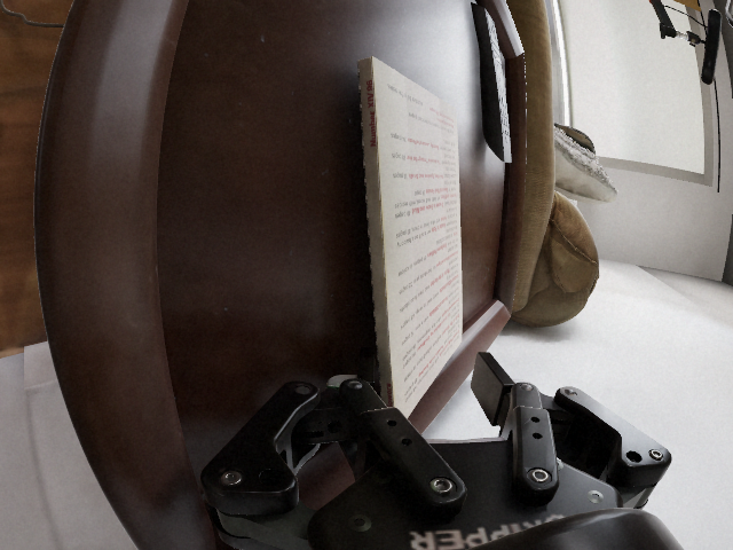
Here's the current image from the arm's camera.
The sofa back cushion at (x=572, y=240) has a depth from the camera of 0.62 metres.
The remote at (x=499, y=136) has a depth from the camera of 0.29 metres.
The surface at (x=242, y=327) has a depth from the camera of 0.10 metres.
The book at (x=406, y=183) has a depth from the camera of 0.15 metres.
The surface at (x=305, y=488) has a depth from the camera of 0.12 metres.
The surface at (x=237, y=234) has a depth from the camera of 0.10 metres.
Along the camera's viewing axis, the surface at (x=336, y=407) is 0.11 metres out.
